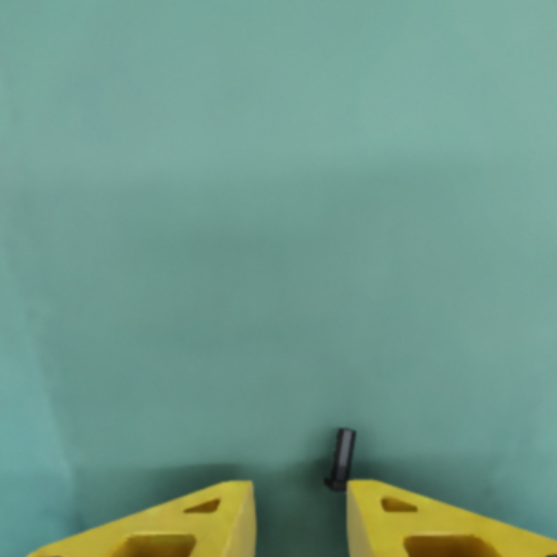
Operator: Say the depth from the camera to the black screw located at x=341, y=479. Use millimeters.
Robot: About 91 millimeters.
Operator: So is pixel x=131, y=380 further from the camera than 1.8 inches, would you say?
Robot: Yes.
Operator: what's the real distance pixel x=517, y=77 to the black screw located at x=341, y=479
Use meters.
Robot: About 0.08 meters.
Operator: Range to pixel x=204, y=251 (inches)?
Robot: About 4 inches.
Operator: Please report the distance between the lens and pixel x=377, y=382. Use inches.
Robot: About 4 inches.
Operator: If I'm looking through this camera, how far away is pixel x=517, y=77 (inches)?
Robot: About 4 inches.
